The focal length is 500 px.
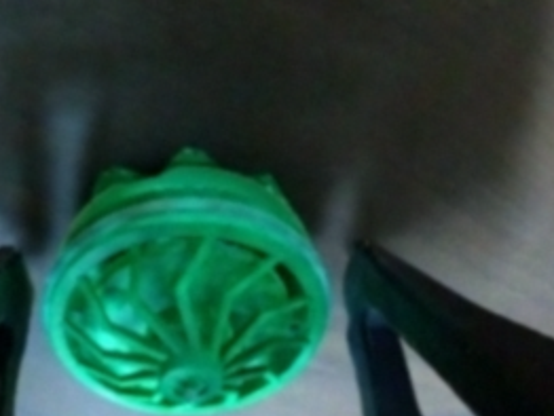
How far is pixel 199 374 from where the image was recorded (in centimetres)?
7.3

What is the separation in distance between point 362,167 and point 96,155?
0.053 m

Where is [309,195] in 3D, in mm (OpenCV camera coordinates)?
(7, -3, 101)

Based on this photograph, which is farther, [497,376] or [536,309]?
[536,309]

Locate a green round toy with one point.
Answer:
[182, 309]

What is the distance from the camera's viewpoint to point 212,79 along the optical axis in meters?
0.085

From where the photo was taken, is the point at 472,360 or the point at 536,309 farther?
the point at 536,309

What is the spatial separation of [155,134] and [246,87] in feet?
0.062

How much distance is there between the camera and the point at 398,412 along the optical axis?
0.087 metres

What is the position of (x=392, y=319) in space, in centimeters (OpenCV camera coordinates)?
(2.0, 1.9, 8.1)

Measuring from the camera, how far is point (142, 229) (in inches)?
2.76

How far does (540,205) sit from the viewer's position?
0.118m

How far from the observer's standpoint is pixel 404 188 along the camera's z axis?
10.5 centimetres

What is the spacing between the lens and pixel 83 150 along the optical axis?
0.087m

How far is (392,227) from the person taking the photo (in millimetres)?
110

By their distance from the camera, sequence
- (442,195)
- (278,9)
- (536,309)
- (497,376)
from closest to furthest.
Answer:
(497,376) → (278,9) → (442,195) → (536,309)

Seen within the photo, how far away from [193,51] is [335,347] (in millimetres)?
84

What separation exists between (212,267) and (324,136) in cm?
3.5
